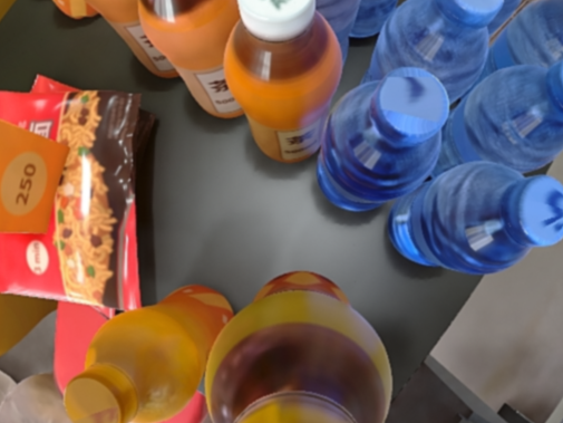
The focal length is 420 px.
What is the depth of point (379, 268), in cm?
36.3
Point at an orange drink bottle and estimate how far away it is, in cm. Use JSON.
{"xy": [259, 70], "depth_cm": 18.0}
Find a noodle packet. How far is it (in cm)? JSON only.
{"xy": [81, 230], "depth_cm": 28.1}
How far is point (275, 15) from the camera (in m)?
0.14
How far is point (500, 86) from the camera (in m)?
0.21
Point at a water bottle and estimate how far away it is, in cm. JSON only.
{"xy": [453, 213], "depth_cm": 21.1}
